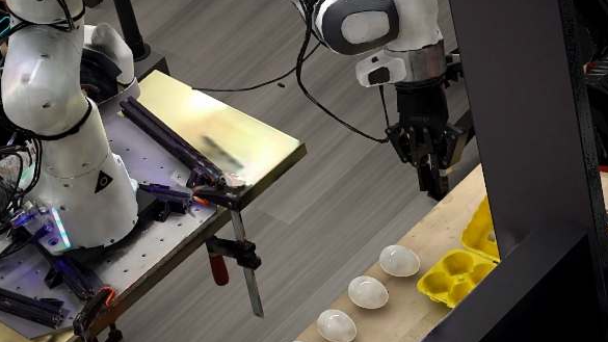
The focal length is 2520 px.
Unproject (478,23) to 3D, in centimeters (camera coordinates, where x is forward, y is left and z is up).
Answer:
(261.3, -18.1, 15.3)

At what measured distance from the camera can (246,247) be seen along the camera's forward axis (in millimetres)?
4003

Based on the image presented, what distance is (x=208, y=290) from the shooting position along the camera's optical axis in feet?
17.008

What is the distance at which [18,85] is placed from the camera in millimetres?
3649

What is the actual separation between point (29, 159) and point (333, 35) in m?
0.665

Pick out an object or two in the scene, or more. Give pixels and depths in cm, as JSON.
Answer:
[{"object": "egg", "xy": [406, 260], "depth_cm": 374.0}]

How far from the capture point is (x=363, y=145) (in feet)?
17.788

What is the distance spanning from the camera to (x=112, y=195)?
3.898 metres

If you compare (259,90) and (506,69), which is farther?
(259,90)

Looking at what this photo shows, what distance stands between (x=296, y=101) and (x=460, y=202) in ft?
5.701

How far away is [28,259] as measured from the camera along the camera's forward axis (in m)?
3.974

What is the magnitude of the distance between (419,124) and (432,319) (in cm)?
28.7

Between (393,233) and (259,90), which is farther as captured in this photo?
(259,90)

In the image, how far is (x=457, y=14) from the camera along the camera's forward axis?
103.48 inches

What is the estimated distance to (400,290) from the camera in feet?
12.300

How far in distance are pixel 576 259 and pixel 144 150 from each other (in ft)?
5.010

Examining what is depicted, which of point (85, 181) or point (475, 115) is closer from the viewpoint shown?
point (475, 115)

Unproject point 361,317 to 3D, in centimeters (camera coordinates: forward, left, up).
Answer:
(372.4, -8.4, -21.6)
